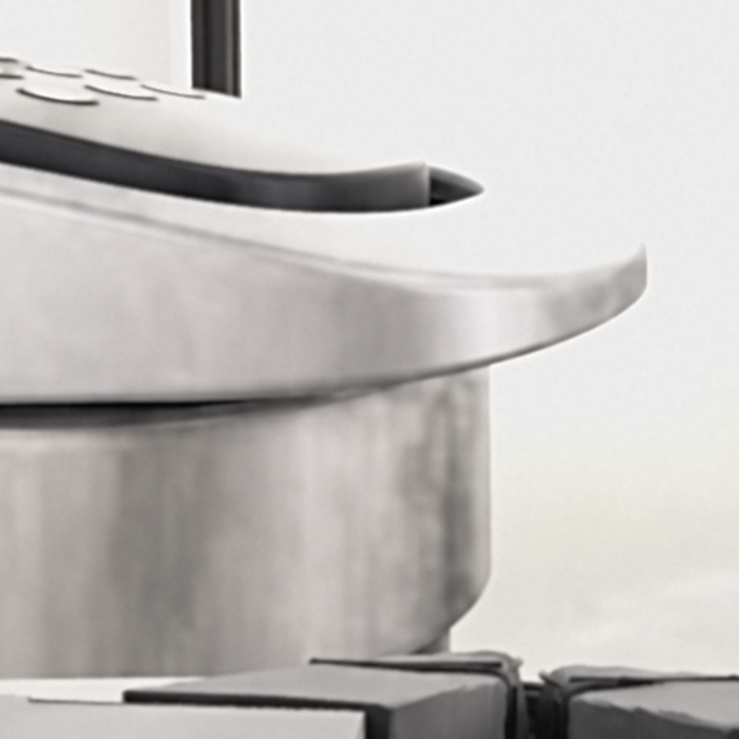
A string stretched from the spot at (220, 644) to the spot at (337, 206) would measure five centimetres.
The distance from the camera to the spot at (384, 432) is nineteen centimetres.
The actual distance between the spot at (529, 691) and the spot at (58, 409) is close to sixty-six centimetres.
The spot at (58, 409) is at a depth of eighteen centimetres.
